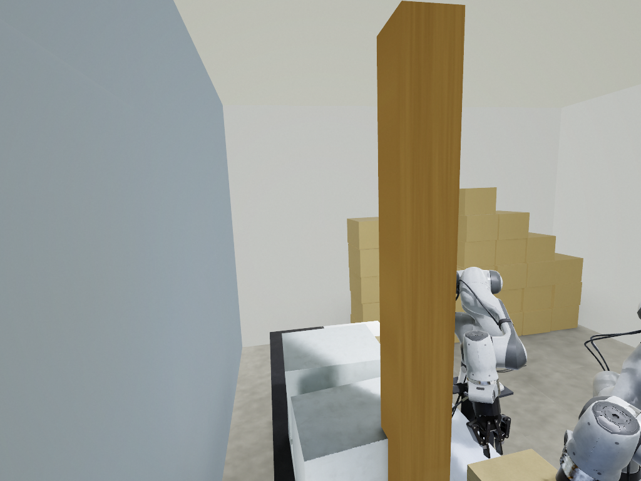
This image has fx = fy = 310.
Please report how much more distance separates the camera from the spot at pixel (497, 428) than from the spot at pixel (599, 455).
Options: 124 cm | 64 cm | 33 cm
33 cm
Compare the depth of the spot at pixel (499, 330) and the spot at pixel (297, 377). Which is farther?
Options: the spot at pixel (499, 330) | the spot at pixel (297, 377)
the spot at pixel (499, 330)
What's the distance to the spot at pixel (475, 383) from the camera position?
Options: 92 cm | 194 cm | 44 cm | 21 cm
92 cm
Say the depth of the spot at pixel (462, 313).
Options: 156 cm | 81 cm
156 cm
Please tell me the depth of the spot at pixel (357, 326) as seen from the camera.
Options: 132 cm | 369 cm | 617 cm | 221 cm
132 cm
Could you work out the distance between the spot at pixel (499, 330) and the spot at pixel (497, 428)?
Options: 18 cm | 34 cm | 62 cm
62 cm
